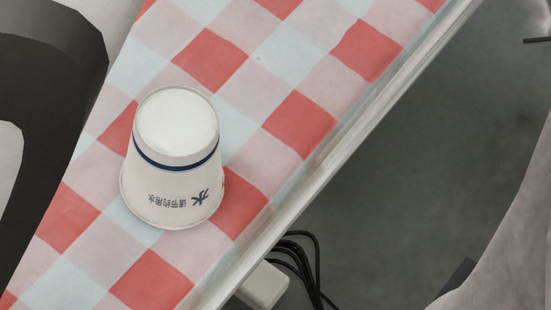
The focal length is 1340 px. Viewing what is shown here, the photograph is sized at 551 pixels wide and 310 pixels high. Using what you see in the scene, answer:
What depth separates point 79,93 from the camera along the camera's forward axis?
14.57 inches

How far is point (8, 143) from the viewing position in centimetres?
37.8

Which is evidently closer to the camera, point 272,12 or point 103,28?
point 103,28

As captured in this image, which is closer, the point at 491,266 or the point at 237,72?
the point at 491,266

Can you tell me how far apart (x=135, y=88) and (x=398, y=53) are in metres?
0.194

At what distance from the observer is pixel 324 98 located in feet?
3.127

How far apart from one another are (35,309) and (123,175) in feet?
0.349

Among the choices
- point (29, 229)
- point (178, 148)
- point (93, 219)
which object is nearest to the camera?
point (29, 229)

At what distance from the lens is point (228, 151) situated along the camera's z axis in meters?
0.926

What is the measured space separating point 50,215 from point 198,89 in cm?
14.0

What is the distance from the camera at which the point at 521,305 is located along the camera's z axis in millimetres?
648

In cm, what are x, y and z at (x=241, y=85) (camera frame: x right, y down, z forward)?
(-2.4, -5.0, 94.9)

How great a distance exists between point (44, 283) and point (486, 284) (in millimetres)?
314

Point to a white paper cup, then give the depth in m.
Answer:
(181,119), 0.841 m

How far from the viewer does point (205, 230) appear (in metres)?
0.894

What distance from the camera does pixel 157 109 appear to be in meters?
0.842

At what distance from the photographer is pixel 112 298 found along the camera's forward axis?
34.08 inches

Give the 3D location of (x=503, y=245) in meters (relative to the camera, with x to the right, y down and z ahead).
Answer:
(0.113, 0.045, 0.660)
